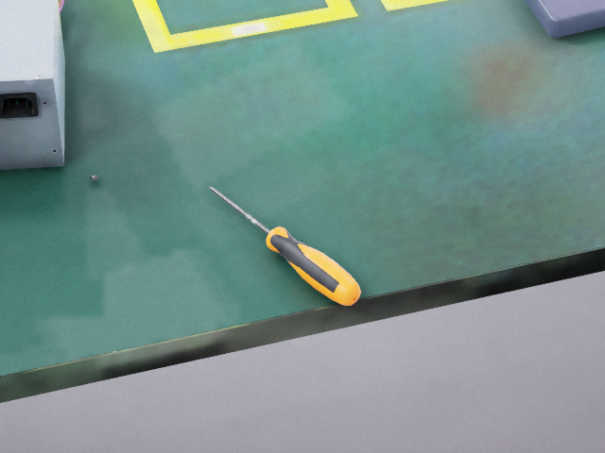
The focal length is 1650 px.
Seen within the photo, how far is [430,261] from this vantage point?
3.984 feet

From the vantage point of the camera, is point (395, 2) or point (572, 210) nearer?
point (572, 210)

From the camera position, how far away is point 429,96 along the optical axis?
1362 mm

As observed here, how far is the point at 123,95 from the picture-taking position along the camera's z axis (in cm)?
136.2

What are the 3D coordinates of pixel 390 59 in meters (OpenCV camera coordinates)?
(0.075, -0.141, 1.400)

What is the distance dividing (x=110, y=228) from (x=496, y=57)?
37.9cm

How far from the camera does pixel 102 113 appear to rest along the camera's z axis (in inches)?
52.91

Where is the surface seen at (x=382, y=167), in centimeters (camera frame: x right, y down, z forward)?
(6.3, -4.6, 129.5)

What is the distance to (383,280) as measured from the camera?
3.935 feet

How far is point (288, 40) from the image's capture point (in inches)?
55.95

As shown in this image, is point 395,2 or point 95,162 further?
point 395,2

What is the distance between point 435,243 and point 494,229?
48 mm

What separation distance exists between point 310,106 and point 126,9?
212mm

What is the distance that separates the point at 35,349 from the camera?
1.147 m

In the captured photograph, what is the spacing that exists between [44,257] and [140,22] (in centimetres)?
30.4

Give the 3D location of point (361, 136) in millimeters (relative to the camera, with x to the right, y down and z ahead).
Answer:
(47, -72, 1323)

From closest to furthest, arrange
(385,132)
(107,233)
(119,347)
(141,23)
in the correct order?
(119,347) < (107,233) < (385,132) < (141,23)

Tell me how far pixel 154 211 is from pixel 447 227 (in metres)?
0.222

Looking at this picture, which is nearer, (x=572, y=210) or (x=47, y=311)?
(x=47, y=311)

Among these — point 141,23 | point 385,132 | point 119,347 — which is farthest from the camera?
point 141,23

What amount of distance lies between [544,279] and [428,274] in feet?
0.299

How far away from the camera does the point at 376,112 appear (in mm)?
1346

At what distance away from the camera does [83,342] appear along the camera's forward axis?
45.37 inches
